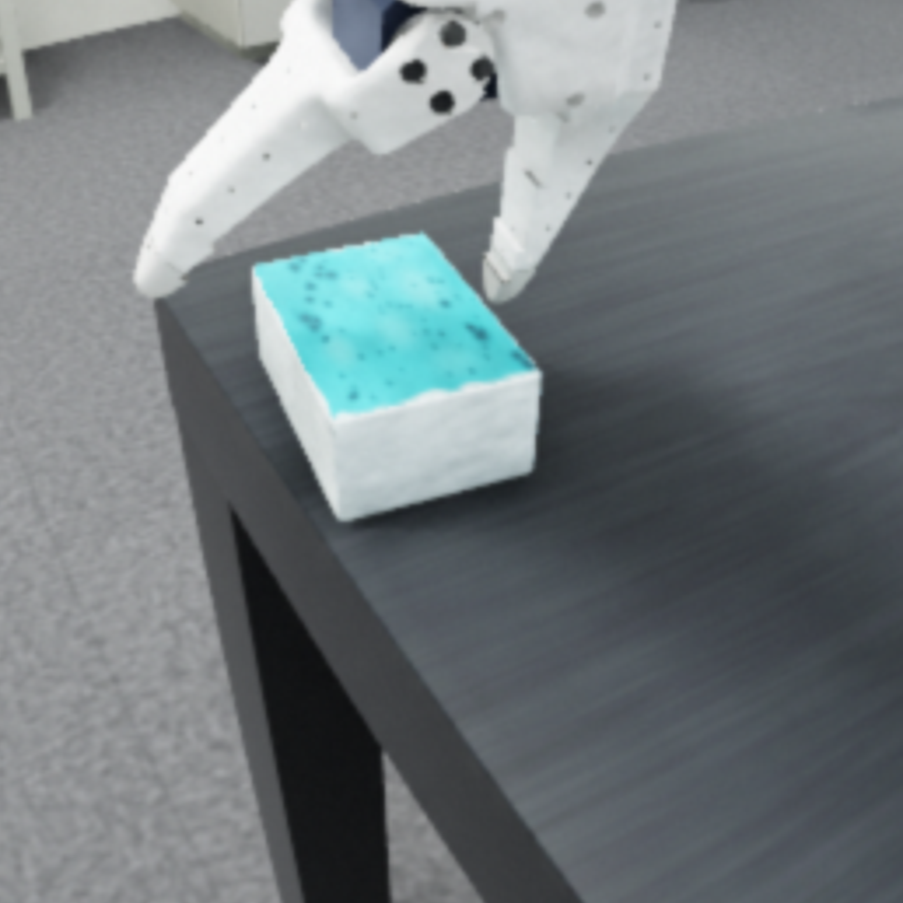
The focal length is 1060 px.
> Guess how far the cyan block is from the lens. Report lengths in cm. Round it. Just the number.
24
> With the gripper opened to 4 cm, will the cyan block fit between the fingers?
No.
